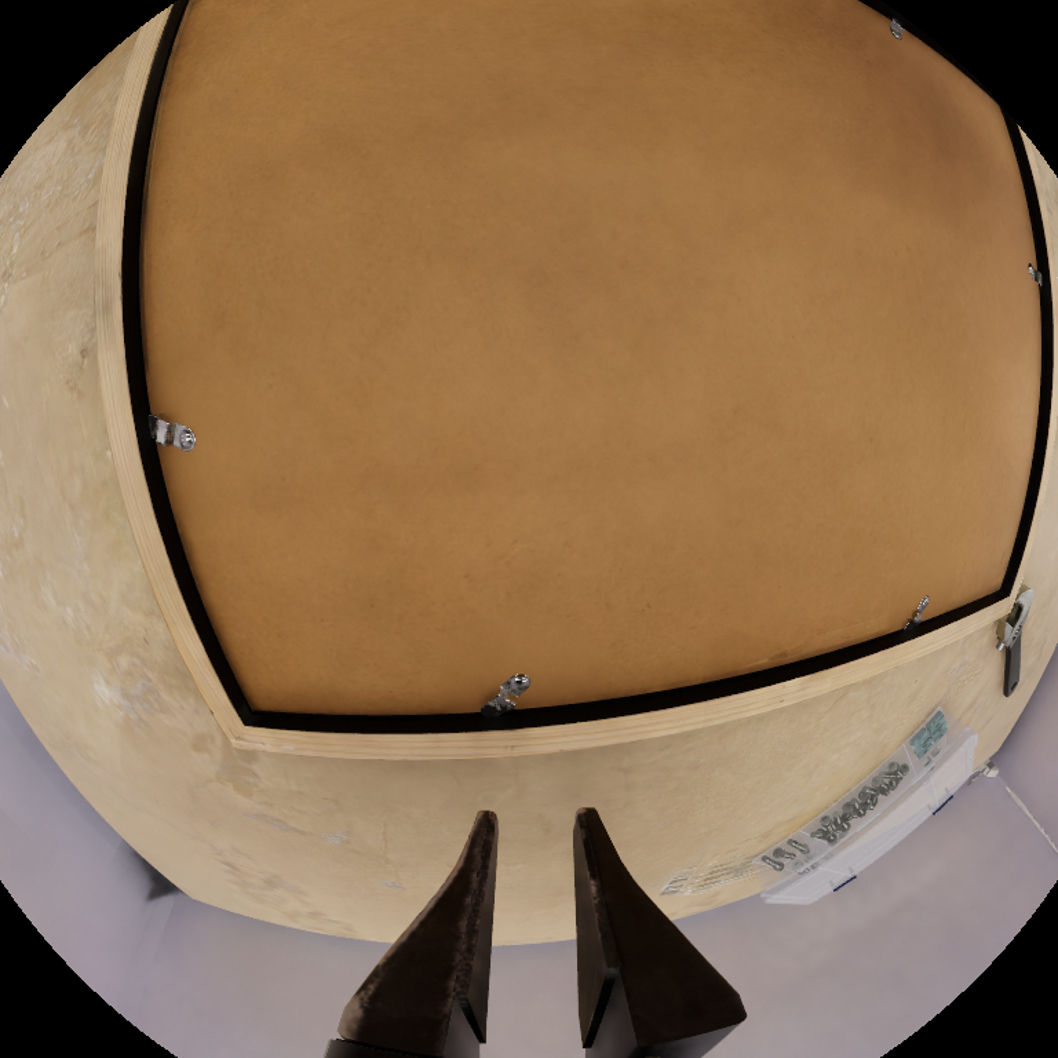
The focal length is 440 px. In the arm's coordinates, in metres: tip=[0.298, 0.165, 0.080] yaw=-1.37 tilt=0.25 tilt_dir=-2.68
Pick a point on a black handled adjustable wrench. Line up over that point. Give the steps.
Black handled adjustable wrench: at (1004, 633)
Where the gripper would land: (525, 721)
Error right in the image ≈ 0.353 m
Error up in the image ≈ -0.006 m (measured parallel to the ground, though from here the point appears above the landing spot)
Image right, in the arm's axes = (cos(yaw), sin(yaw)) = (cos(-1.37), sin(-1.37)) = (0.199, -0.980)
Image up, in the arm's axes = (-sin(yaw), cos(yaw)) = (0.980, 0.199)
Move = error right * image right + error up * image up = 0.353 * (0.199, -0.980) + (-0.006) * (0.980, 0.199) = (0.064, -0.347) m
New position = tip + move = (0.298, 0.165) + (0.064, -0.347) = (0.362, -0.182) m
Distance to move = sqrt(0.064^2 + (-0.347)^2) = 0.353 m
Lined up to begin with (within 0.02 m)? 0.353 >= 0.02, so no
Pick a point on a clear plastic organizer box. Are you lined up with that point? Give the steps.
Clear plastic organizer box: at (817, 871)
Where the gripper would land: (525, 721)
Error right in the image ≈ 0.209 m
Error up in the image ≈ -0.175 m
Image right, in the arm's axes = (cos(yaw), sin(yaw)) = (cos(-1.37), sin(-1.37)) = (0.199, -0.980)
Image up, in the arm's axes = (-sin(yaw), cos(yaw)) = (0.980, 0.199)
Move = error right * image right + error up * image up = 0.209 * (0.199, -0.980) + (-0.175) * (0.980, 0.199) = (-0.130, -0.240) m
New position = tip + move = (0.298, 0.165) + (-0.130, -0.240) = (0.168, -0.075) m
Distance to move = sqrt((-0.130)^2 + (-0.240)^2) = 0.273 m
Lined up (within 0.02 m)? 0.273 >= 0.02, so no
